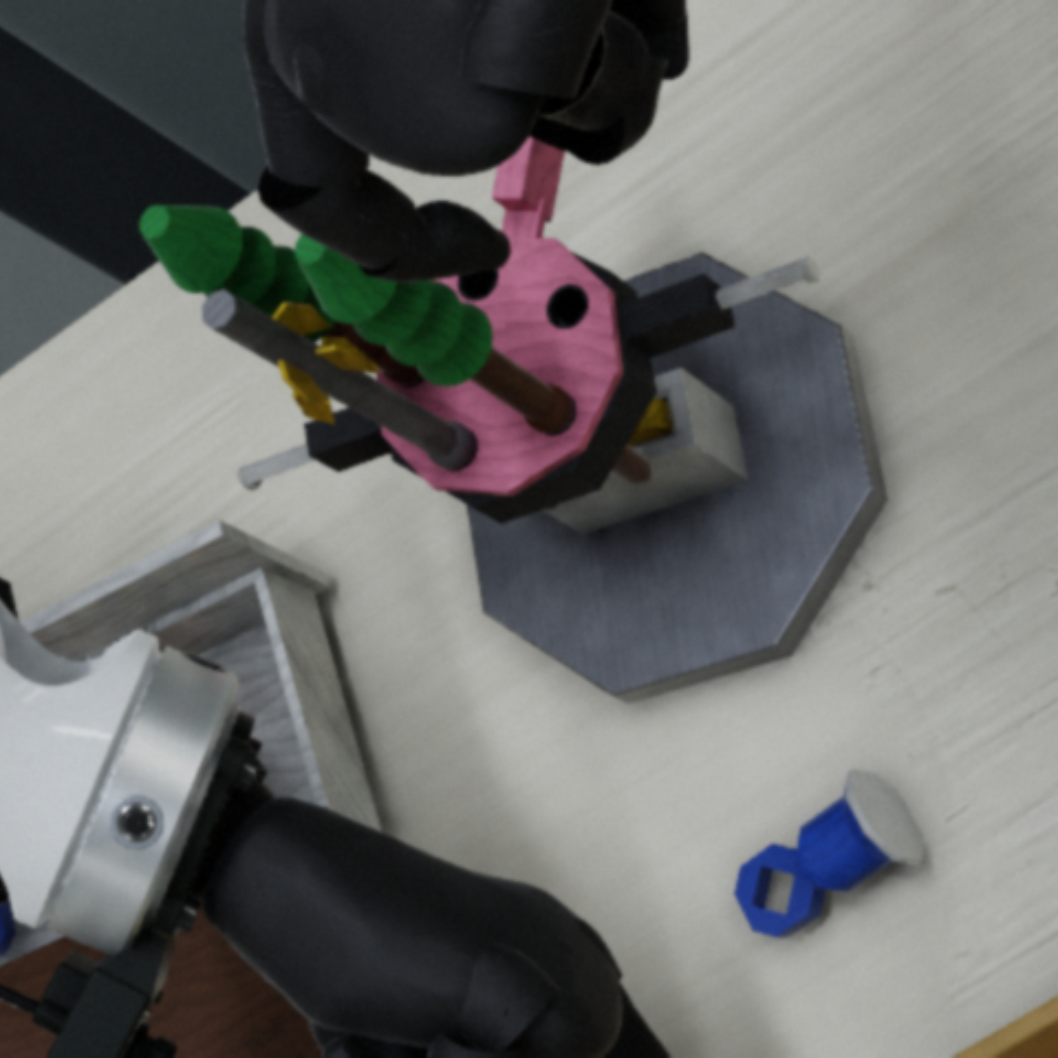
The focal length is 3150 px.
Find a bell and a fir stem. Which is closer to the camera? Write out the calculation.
Bell: pixel (847, 825), depth ≈ 92.4 cm
Fir stem: pixel (406, 314), depth ≈ 80.3 cm
Compare the depths: 80.3 < 92.4
Answer: fir stem
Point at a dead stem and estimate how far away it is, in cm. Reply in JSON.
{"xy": [322, 364], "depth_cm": 83.2}
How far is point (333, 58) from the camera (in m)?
0.659
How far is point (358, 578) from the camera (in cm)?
106.3
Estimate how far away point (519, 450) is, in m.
0.893
